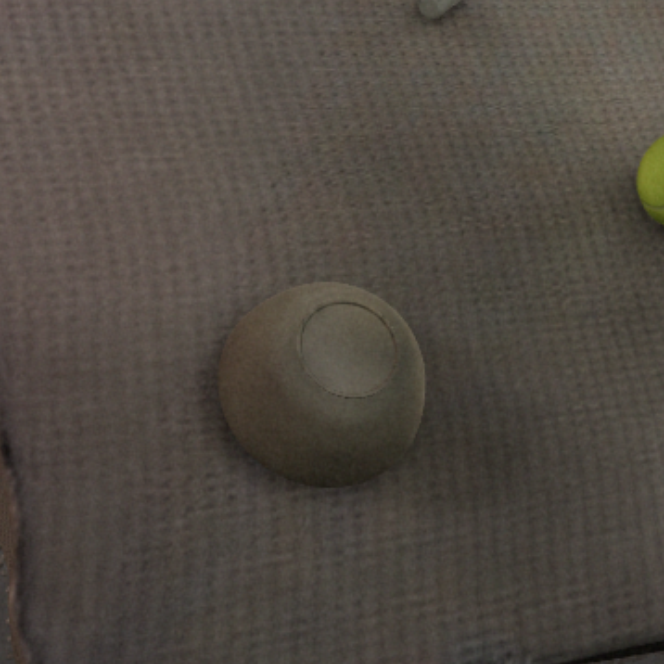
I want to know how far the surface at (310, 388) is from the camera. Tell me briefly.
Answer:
About 21.3 in.
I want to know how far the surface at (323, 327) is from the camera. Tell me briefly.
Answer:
About 21.9 in.
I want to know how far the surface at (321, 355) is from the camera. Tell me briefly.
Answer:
About 21.6 in.
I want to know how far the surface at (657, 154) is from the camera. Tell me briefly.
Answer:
About 26.7 in.
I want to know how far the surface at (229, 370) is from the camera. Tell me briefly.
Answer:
About 22.7 in.
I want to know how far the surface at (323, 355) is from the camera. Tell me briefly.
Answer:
About 21.6 in.
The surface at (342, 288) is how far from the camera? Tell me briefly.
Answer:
Around 22.7 in.
